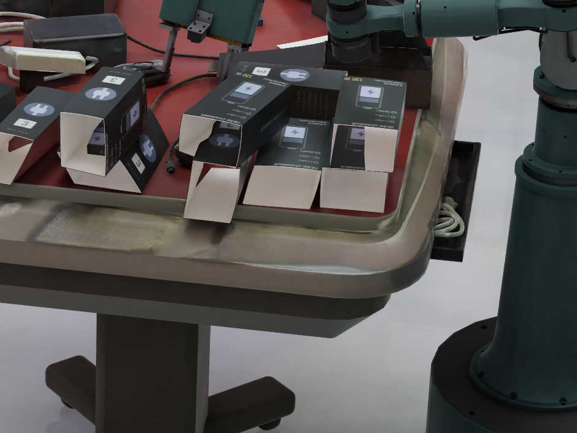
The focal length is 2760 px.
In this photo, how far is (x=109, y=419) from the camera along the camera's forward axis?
4860 millimetres

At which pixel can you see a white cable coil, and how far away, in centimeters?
(449, 207), 447.4 centimeters

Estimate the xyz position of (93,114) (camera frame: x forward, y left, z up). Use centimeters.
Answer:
(418.2, 29.5, 15.4)

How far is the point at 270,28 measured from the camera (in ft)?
16.023

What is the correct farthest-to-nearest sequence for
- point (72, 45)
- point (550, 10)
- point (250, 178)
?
point (72, 45)
point (250, 178)
point (550, 10)

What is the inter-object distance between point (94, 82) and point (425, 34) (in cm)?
53.5

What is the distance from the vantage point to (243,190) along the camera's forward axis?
4327 millimetres

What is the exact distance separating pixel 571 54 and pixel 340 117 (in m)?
0.471

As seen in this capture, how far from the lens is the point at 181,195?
14.114 feet

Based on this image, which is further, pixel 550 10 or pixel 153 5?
pixel 153 5

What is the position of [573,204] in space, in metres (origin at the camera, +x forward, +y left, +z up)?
(4.616, -0.477, 0.020)

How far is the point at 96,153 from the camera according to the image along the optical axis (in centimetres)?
428.2

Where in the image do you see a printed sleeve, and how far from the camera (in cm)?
(268, 114), 422.7 cm

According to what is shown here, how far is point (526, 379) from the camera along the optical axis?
15.612ft

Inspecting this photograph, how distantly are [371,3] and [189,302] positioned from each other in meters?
0.845

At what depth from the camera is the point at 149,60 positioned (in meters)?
4.743

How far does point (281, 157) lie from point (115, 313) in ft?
1.302

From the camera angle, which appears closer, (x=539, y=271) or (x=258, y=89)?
(x=258, y=89)

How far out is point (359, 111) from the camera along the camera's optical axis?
13.952 ft
